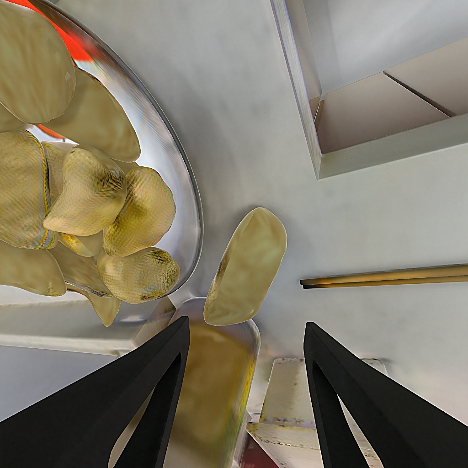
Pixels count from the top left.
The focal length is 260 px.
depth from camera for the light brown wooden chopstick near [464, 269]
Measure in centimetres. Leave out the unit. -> 14.4
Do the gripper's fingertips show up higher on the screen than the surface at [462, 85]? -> no
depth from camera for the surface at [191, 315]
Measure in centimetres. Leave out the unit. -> 21.9
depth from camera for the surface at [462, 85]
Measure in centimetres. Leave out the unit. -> 30.9
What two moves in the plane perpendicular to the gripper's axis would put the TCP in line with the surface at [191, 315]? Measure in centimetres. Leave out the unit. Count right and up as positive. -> [-4.6, -6.4]
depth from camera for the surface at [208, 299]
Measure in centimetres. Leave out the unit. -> 14.6
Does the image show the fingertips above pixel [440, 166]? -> no
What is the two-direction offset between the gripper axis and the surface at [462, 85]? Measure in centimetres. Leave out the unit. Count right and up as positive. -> [25.1, 13.3]
